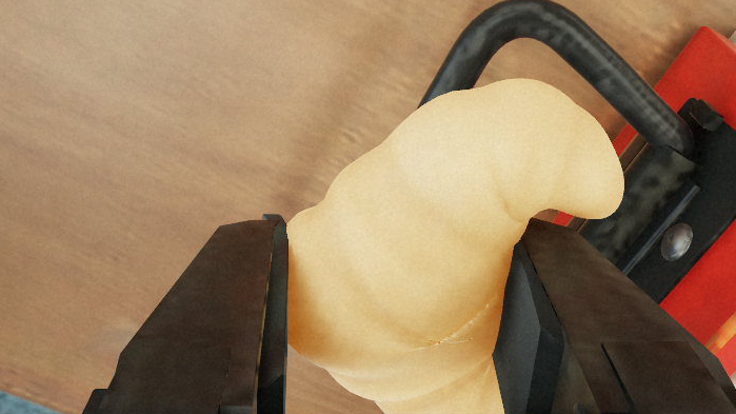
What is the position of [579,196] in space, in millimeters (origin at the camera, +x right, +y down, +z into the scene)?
(28, -1, 103)

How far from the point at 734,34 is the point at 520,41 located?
2.23 inches

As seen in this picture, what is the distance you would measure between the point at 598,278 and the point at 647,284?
88 millimetres

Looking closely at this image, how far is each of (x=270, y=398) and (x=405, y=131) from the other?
0.133 ft

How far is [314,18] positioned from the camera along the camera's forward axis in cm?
20.9

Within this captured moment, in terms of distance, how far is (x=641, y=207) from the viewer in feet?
0.60

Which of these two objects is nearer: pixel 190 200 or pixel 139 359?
pixel 139 359

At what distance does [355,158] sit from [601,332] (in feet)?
0.49

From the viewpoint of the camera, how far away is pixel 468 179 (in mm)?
98

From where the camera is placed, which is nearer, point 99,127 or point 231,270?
point 231,270

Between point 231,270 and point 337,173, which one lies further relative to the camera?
point 337,173

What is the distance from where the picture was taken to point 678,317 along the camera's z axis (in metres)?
0.17

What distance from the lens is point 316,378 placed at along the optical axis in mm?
275

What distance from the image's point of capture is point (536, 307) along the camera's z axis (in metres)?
0.09

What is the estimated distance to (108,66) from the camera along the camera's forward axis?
217mm

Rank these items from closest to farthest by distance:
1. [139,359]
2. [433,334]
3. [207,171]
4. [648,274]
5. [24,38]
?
1. [139,359]
2. [433,334]
3. [648,274]
4. [24,38]
5. [207,171]

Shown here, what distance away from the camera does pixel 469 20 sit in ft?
0.69

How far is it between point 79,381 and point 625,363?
24.1cm

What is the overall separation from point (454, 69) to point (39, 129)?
12.8cm

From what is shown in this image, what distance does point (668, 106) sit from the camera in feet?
0.58

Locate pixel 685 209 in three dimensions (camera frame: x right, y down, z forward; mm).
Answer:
(73, 0, 177)

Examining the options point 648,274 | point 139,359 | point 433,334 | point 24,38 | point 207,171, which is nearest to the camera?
point 139,359

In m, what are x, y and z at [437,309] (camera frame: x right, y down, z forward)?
(0.009, 0.014, 0.105)
